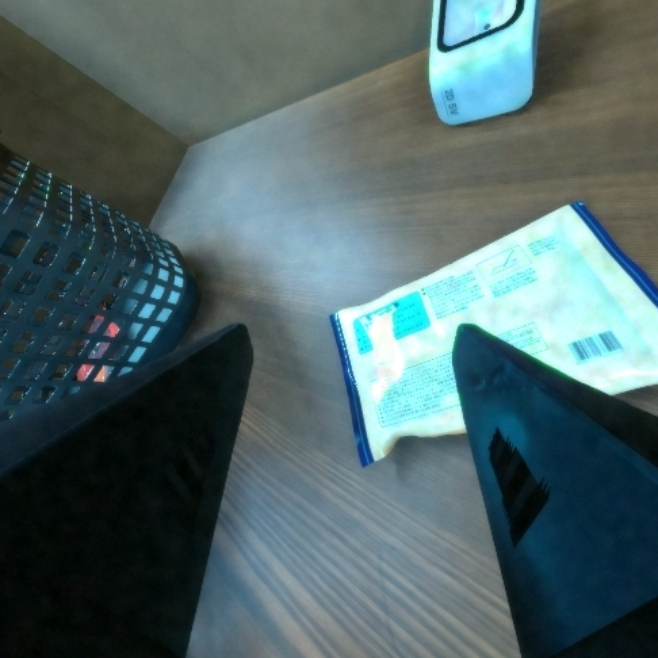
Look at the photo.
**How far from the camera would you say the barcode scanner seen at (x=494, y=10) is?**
Approximately 0.218m.

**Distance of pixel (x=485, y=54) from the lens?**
Approximately 0.206m.

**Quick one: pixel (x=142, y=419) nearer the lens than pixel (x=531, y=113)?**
Yep.

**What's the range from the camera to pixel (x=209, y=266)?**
Approximately 0.522m.

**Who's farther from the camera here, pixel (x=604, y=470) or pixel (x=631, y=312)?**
Pixel (x=631, y=312).

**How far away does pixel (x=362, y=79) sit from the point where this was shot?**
Approximately 0.395m.

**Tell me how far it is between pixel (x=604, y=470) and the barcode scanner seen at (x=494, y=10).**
Approximately 0.392m.

